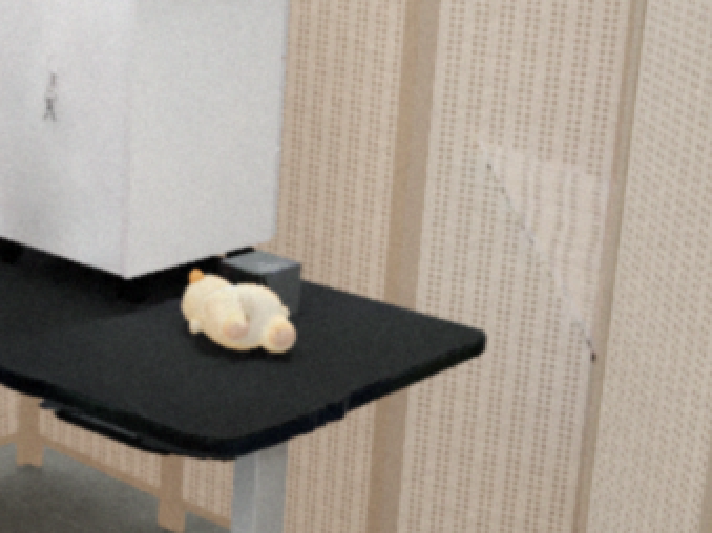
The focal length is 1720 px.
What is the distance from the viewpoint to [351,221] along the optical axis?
3.306 metres

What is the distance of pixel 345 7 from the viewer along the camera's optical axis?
3.223 metres

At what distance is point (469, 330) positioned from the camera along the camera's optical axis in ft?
9.467

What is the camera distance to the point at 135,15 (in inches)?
106.55

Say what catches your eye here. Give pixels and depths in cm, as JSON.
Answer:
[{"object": "yellow plush toy", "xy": [244, 311], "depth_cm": 266.5}, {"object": "white cabinet", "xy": [177, 80], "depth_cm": 281.9}]

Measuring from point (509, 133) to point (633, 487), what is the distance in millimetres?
880

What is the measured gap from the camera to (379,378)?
2.627 meters

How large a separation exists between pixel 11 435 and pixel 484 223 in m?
1.442

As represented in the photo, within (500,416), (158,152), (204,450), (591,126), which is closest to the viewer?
(204,450)

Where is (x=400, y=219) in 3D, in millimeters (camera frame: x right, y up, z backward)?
(82, 88, -3225)

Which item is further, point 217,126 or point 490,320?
point 490,320

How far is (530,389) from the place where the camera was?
320.1 centimetres

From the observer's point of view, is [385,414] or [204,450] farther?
[385,414]

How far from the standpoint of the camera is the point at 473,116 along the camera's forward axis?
3.122 m

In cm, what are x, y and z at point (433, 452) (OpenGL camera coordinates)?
(14.9, -35.7, -331.3)

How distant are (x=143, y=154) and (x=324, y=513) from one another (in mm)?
1014

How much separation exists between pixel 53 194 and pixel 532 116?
0.858 m

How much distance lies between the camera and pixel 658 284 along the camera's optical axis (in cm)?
233.4
